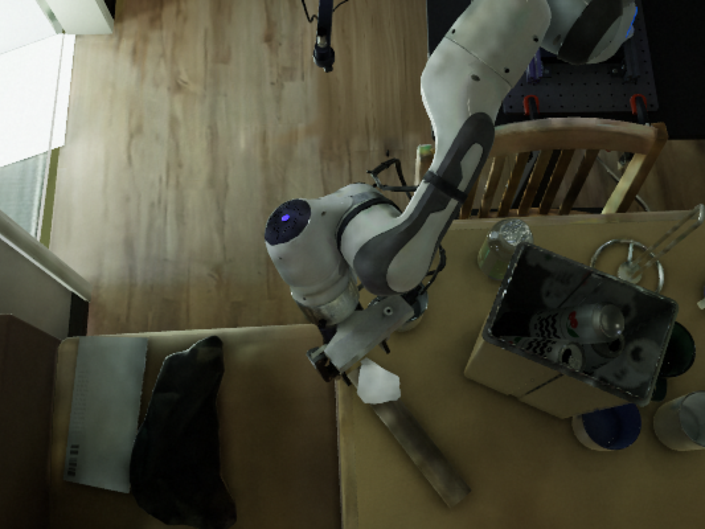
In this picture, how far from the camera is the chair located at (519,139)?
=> 1.33 m
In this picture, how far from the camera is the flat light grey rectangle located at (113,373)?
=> 1.57 m
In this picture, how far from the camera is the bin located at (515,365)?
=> 1.03 m
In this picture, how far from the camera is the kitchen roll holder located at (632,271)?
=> 1.32 m
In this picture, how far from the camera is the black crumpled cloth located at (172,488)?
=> 1.45 m
